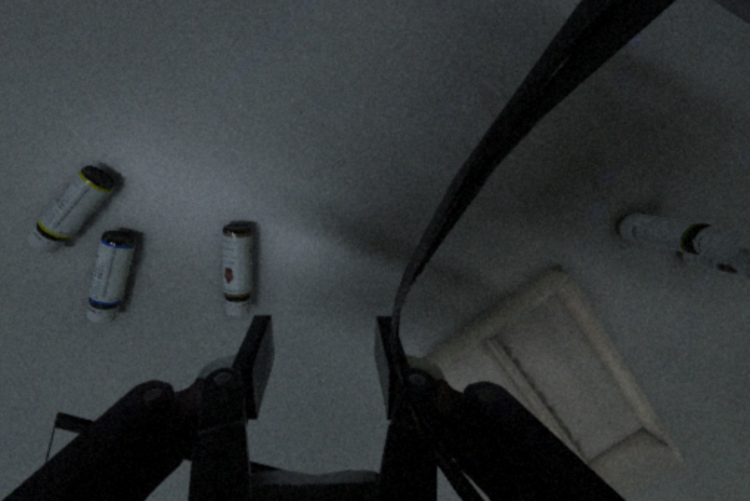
**Question:** Point x=70, y=15 is the target. How far do I shift sideways and vertically to align?
A. right 18.8 cm, up 17.1 cm B. right 18.8 cm, down 17.1 cm C. left 18.8 cm, up 17.1 cm D. left 18.8 cm, down 17.1 cm
**Answer:** C

**Question:** How far left or right should I steer the arm to line up with the white vial at x=241, y=256?
A. left 7.2 cm B. right 7.2 cm
**Answer:** A

**Question:** Which way is point x=30, y=197, left or right of the gripper jaws?
A. left B. right
**Answer:** A

**Question:** Would moving the gripper 33 cm in its pointing direction leave it still before point x=30, y=197?
A. Yes B. No
**Answer:** B

**Question:** How much reach is still needed along the approach axis to get level with the white vial at x=241, y=256?
A. 17.5 cm B. 11.8 cm
**Answer:** B

**Question:** Measure the sideways offset of point x=281, y=297 from the jaws.
A. right 4.5 cm B. left 4.5 cm
**Answer:** B

**Question:** How far should the end effector advance along its axis to be level with point x=70, y=15?
A. 14.5 cm B. 8.8 cm
**Answer:** A

